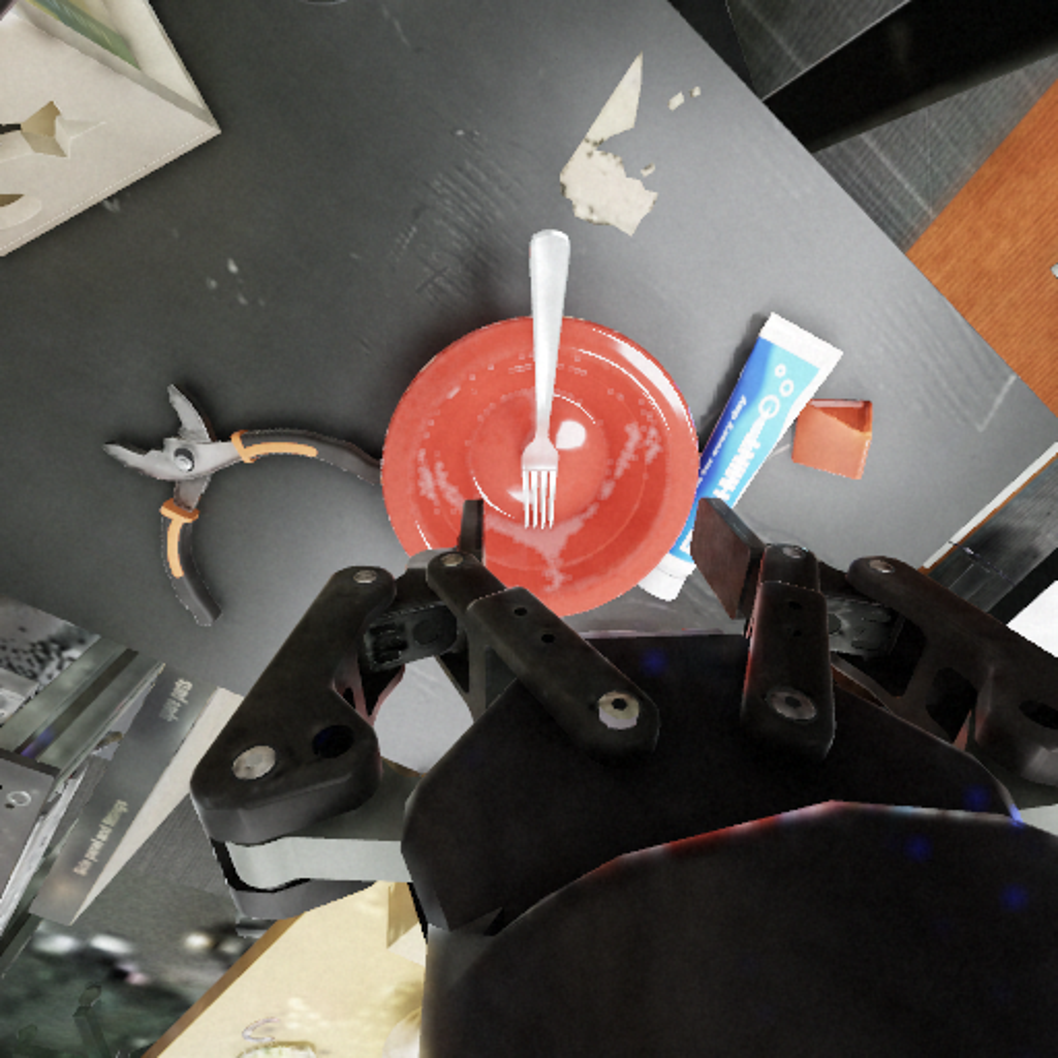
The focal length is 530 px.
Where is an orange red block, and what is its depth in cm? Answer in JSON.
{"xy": [844, 424], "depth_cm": 31.7}
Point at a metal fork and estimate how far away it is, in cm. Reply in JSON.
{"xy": [546, 269], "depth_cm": 24.3}
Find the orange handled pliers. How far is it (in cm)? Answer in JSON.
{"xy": [184, 461], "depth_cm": 31.3}
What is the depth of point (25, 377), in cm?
30.2
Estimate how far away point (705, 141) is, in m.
0.276
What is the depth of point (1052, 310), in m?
1.037
